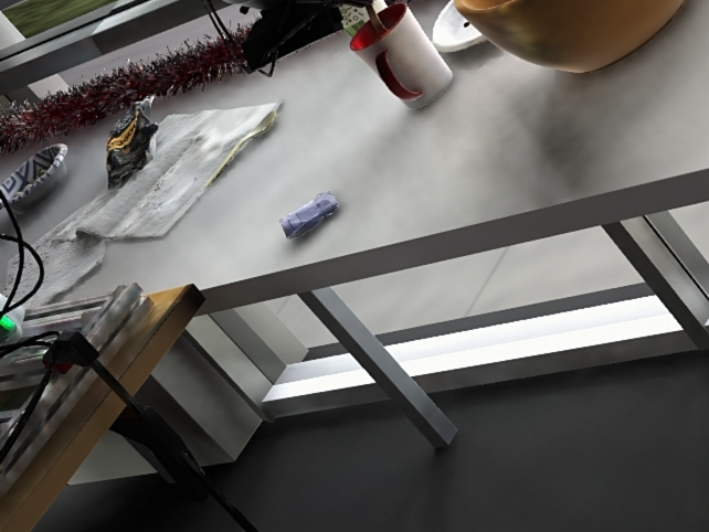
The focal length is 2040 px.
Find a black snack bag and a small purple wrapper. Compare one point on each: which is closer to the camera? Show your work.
Black snack bag: at (139, 129), depth ~ 303.2 cm
Small purple wrapper: at (299, 221), depth ~ 246.7 cm
Comparison: 246.7 < 303.2
Closer to the camera: small purple wrapper
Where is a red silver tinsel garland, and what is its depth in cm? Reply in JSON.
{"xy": [212, 56], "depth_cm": 311.5}
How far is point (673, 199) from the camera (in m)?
2.035
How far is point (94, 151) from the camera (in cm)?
328.0
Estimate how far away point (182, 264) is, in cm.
264.9
